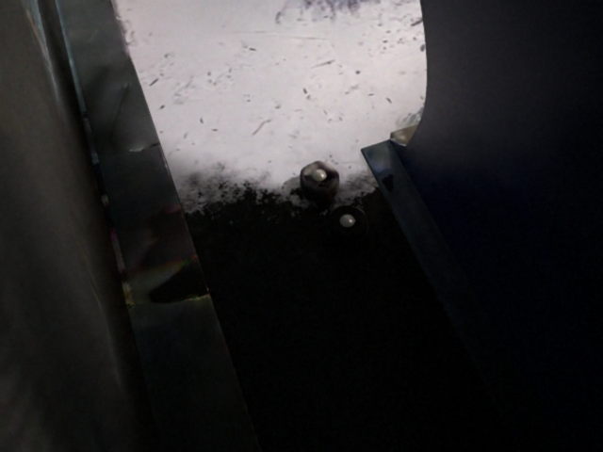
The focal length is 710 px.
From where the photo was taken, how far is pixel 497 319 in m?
0.264

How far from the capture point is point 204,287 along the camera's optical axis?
28.6cm

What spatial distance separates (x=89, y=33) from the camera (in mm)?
366

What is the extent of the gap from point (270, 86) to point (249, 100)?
0.013 m

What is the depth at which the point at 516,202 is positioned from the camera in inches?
8.56

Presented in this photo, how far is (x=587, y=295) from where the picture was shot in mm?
195

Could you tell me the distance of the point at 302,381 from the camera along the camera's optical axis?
0.264 m

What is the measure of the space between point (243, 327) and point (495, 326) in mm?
97

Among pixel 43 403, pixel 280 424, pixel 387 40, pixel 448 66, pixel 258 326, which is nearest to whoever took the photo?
pixel 43 403

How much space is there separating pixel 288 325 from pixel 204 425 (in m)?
0.049

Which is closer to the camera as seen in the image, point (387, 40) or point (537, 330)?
point (537, 330)

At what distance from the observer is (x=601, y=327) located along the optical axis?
193 mm

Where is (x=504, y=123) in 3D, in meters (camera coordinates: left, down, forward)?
(-0.060, -0.030, 0.208)

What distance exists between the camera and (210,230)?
301mm

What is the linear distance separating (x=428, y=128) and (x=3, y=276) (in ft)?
0.534

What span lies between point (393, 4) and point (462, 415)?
0.711ft

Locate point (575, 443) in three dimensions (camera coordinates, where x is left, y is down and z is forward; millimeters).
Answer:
(-91, 72, 234)

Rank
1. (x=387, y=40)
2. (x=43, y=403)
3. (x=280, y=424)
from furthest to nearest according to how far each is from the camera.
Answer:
(x=387, y=40) > (x=280, y=424) > (x=43, y=403)

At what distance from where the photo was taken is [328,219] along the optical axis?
29.2cm

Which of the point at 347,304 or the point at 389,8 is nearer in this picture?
the point at 347,304

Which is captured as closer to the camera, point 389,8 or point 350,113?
point 350,113

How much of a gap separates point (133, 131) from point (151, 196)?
39 millimetres

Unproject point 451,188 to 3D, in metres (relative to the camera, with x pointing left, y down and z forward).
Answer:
(-0.057, -0.014, 0.266)
